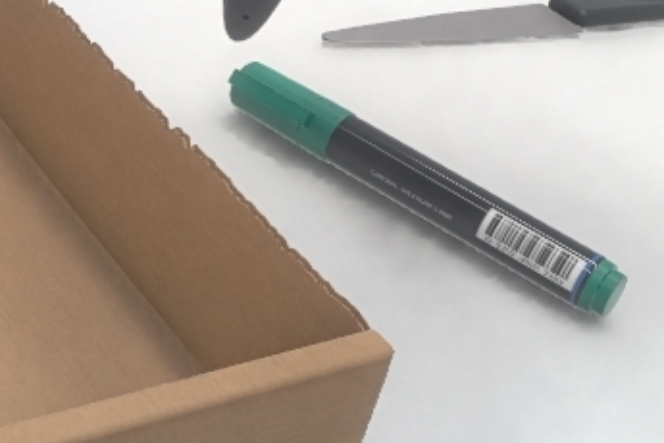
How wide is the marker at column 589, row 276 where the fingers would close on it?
16mm
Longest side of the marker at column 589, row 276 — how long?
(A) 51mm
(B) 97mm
(B)
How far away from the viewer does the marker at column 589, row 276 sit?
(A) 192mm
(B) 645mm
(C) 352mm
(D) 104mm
(C)
